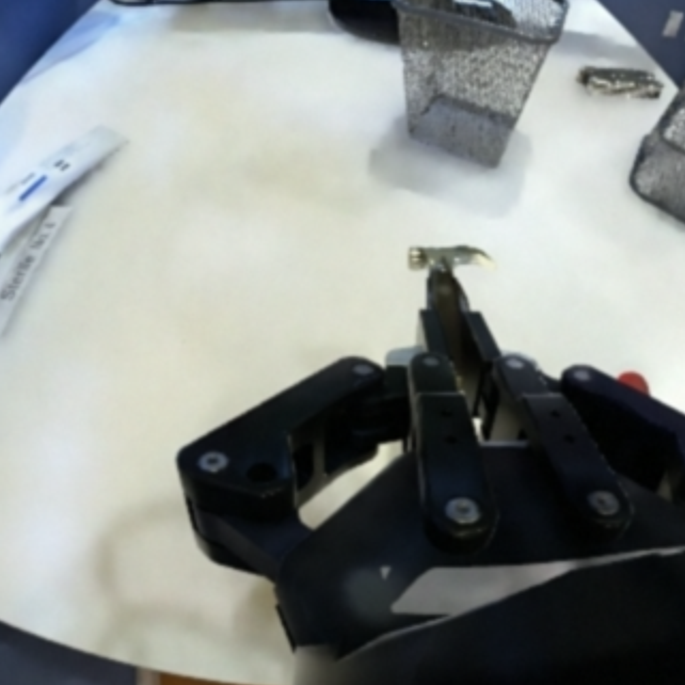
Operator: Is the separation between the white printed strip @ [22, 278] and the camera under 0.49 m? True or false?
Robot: true
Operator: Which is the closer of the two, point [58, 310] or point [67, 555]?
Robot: The closer one is point [67, 555].
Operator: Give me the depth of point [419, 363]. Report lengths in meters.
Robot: Roughly 0.122 m from the viewpoint.
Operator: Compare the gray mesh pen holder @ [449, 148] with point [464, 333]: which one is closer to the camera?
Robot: That's point [464, 333].
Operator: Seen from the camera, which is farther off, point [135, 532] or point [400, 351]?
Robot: Point [135, 532] is the more distant one.
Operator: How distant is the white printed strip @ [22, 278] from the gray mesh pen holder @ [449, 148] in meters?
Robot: Just about 0.303 m.
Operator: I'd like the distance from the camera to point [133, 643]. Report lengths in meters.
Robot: Estimated at 0.167 m.
